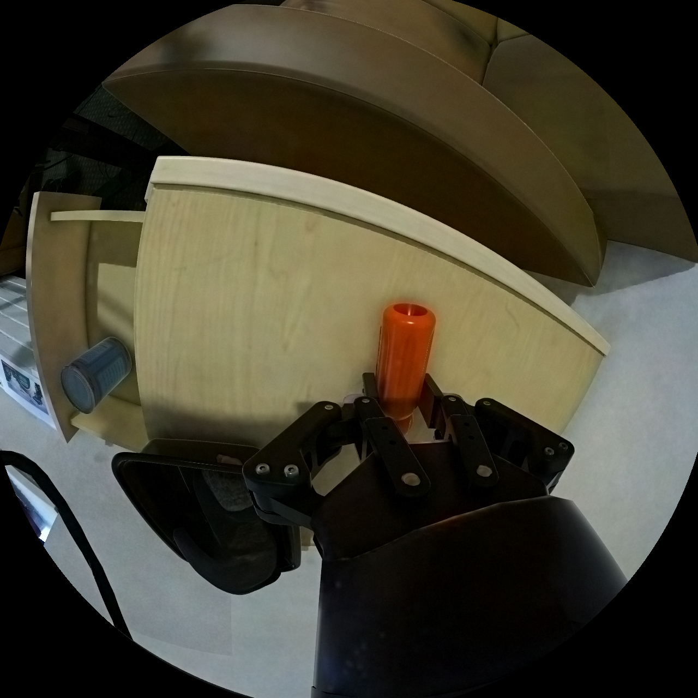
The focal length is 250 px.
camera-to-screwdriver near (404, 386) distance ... 5.5 inches
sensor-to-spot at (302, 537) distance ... 9.9 inches
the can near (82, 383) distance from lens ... 7.6 inches
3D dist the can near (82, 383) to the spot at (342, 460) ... 13.8 inches
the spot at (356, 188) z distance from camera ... 4.6 inches
